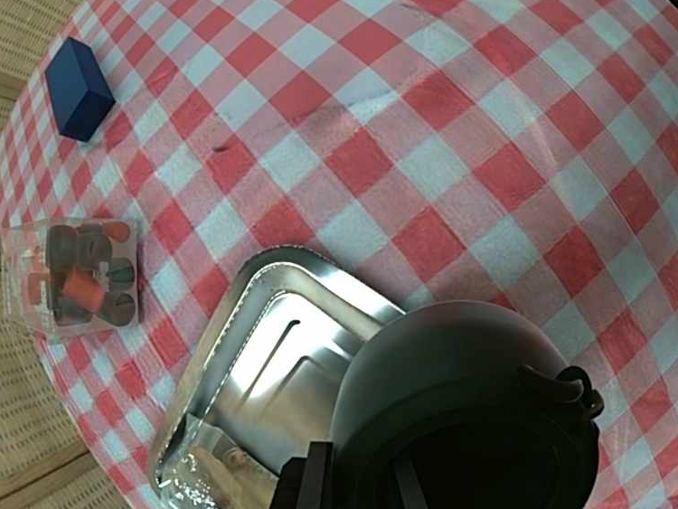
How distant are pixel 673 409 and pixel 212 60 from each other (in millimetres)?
416

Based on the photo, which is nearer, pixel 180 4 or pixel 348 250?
pixel 348 250

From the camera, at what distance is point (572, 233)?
6.20 inches

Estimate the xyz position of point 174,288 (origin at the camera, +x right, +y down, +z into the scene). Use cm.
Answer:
(-11.4, 2.3, 21.6)

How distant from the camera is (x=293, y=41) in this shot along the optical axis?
199 mm

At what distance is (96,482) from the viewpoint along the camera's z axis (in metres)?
0.416

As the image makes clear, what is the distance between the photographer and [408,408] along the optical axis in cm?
7.0

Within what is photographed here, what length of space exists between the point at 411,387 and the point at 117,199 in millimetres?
265

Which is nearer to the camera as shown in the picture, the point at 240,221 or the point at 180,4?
the point at 240,221

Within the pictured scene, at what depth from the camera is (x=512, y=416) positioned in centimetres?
6.5

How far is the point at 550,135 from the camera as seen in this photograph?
0.527 ft

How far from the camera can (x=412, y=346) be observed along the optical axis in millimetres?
89

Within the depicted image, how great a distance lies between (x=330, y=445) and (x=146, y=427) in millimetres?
231

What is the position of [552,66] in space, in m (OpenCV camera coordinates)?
(0.131, -0.120, 0.159)

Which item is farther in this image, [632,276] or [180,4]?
[180,4]

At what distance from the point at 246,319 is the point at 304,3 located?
0.223m

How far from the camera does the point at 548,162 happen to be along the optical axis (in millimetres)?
161
